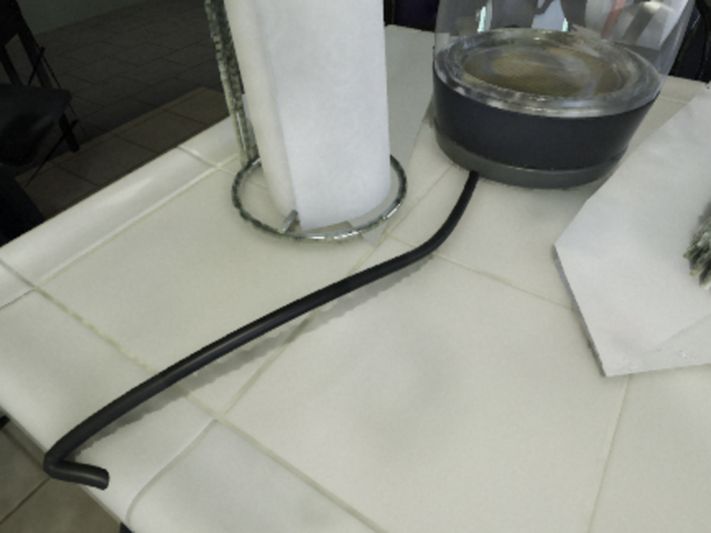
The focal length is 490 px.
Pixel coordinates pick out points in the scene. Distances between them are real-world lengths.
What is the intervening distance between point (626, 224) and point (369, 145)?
0.560 feet

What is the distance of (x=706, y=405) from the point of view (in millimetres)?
231

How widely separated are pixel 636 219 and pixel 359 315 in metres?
0.192

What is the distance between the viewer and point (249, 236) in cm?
32.0

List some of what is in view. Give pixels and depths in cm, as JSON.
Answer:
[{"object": "black cord", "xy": [84, 476], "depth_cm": 20.3}]

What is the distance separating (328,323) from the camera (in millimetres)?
268

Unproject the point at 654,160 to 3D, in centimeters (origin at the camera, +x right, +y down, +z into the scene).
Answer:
(21.3, -7.6, 34.6)

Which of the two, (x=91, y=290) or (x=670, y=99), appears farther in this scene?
(x=670, y=99)

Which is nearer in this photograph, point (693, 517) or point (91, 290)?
point (693, 517)

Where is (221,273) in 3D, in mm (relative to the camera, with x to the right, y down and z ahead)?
(-82, 4, 296)

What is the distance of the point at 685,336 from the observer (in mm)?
254

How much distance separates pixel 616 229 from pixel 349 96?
18.6 cm

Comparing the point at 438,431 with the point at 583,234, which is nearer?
the point at 438,431

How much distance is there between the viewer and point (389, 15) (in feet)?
3.370

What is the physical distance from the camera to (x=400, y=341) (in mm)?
259

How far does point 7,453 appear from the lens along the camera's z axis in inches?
46.61

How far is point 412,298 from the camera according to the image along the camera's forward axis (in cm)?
28.0

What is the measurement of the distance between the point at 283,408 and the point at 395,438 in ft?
0.176
